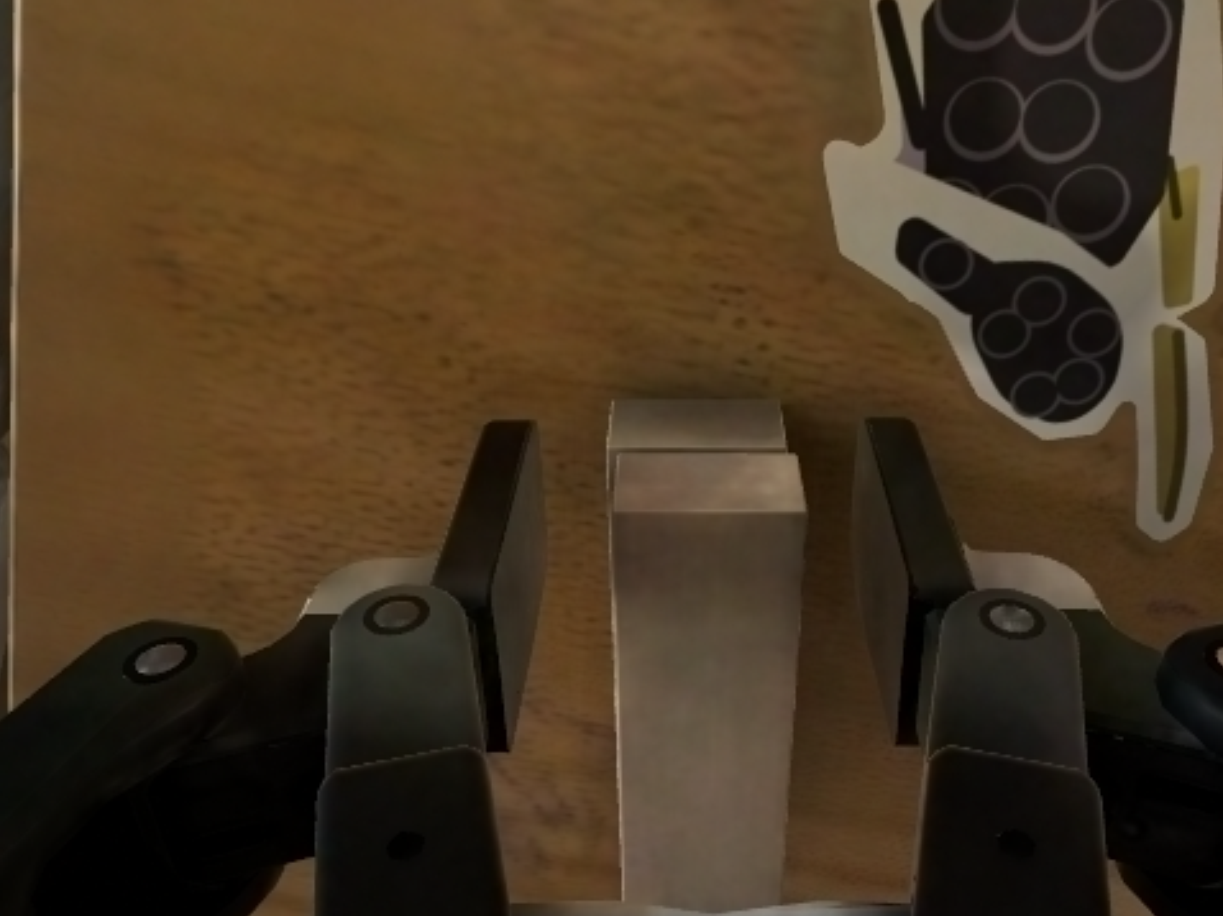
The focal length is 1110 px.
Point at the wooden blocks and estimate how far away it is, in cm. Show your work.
Pixel: (715, 564)
Edge pixels: (616, 683), (795, 683)
Span in the image = 795 - 616 = 179 px
Real span ≈ 2.4 cm
Depth = focal length * real span / span in the image = 1110 * 2.4 / 179 = 14.9 cm
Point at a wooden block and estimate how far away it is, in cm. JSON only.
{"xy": [689, 428], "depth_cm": 15.4}
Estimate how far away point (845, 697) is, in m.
0.189
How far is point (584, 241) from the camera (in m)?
0.152
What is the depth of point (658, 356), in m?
0.159
